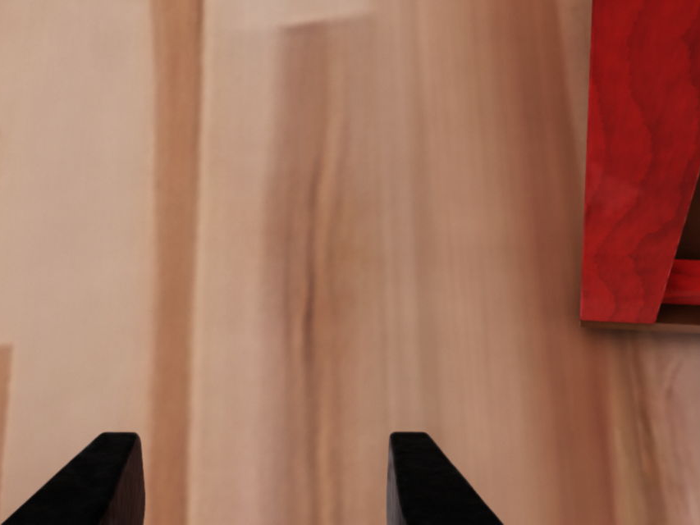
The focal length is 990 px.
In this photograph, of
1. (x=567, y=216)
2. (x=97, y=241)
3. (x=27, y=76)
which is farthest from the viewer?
(x=27, y=76)

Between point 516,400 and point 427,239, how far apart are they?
40mm

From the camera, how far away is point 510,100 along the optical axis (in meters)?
0.222

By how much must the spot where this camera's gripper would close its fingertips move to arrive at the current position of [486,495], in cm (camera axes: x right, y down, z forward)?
(3.6, 2.2, 8.7)

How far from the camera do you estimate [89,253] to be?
231 millimetres

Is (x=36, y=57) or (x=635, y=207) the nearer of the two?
(x=635, y=207)

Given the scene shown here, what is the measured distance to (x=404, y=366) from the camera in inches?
8.15

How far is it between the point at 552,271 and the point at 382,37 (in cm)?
7.0

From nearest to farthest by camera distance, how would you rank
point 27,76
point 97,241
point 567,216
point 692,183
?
point 692,183, point 567,216, point 97,241, point 27,76

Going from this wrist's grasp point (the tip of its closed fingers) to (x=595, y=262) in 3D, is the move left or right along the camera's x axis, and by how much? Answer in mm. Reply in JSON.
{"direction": "right", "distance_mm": 49}

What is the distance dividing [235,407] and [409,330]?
4.1 cm

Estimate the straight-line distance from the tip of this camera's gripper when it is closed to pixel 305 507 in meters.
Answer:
0.097

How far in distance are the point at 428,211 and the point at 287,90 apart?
4.7 cm

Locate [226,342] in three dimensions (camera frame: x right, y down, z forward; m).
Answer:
(-0.027, 0.018, 0.217)

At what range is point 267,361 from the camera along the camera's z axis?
21.3cm

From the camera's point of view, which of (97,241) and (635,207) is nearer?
(635,207)

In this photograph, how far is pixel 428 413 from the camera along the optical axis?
0.203 m

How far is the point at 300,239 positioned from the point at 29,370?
0.069m

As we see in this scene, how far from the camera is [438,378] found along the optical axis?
0.672 ft

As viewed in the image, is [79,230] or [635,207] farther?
[79,230]

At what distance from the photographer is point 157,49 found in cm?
24.6

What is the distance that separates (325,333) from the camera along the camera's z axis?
213 millimetres

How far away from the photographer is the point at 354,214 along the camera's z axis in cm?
22.1

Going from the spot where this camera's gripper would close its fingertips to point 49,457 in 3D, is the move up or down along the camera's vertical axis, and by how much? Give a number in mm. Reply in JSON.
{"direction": "down", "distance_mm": 20}

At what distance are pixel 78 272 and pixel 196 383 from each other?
0.041m

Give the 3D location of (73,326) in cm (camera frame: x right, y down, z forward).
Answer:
(-6.3, 1.5, 22.6)

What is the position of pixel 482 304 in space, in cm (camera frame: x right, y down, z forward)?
(2.8, 0.9, 20.8)
